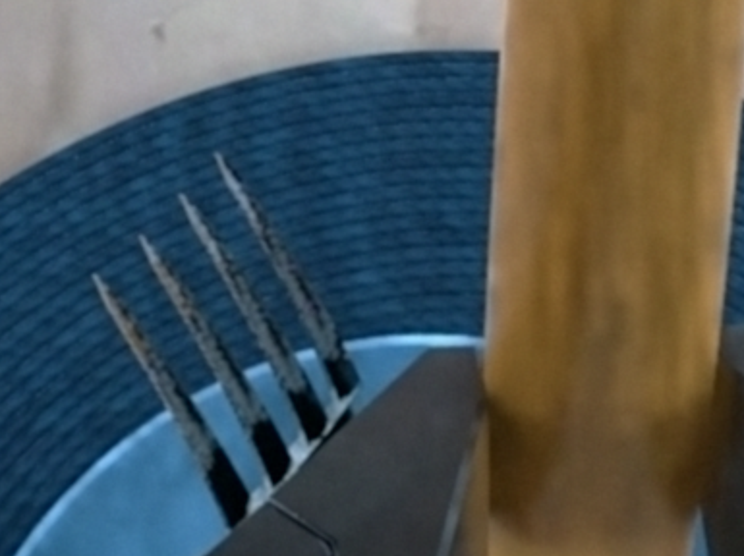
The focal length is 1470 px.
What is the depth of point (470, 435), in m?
0.089
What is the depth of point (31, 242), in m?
0.354
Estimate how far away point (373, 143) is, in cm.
36.6
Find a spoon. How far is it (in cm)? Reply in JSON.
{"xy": [654, 91], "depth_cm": 7.2}
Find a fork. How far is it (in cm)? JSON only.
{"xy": [215, 460], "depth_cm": 16.4}
